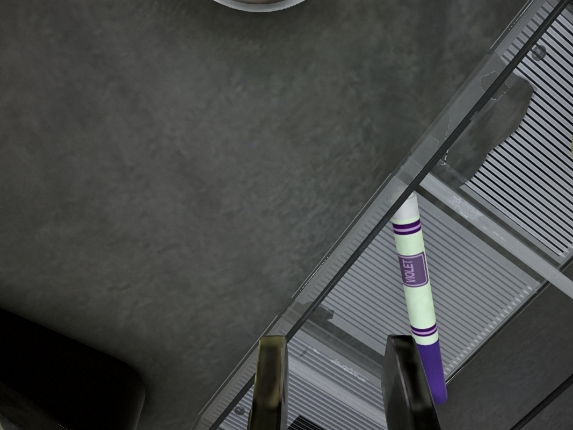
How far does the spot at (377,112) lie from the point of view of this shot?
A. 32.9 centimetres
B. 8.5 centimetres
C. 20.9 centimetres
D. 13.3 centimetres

C. 20.9 centimetres

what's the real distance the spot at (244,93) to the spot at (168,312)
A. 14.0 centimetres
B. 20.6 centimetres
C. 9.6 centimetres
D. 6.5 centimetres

A. 14.0 centimetres

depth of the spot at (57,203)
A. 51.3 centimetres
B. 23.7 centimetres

B. 23.7 centimetres

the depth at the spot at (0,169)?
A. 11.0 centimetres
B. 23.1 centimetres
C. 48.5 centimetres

B. 23.1 centimetres

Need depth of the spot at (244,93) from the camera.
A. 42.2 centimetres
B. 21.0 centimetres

B. 21.0 centimetres

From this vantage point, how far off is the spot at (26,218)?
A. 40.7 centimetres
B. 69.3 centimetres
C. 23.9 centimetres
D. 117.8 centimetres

C. 23.9 centimetres

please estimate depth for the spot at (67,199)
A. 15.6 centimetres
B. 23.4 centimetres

B. 23.4 centimetres

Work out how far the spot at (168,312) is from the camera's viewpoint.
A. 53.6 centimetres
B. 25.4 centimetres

B. 25.4 centimetres

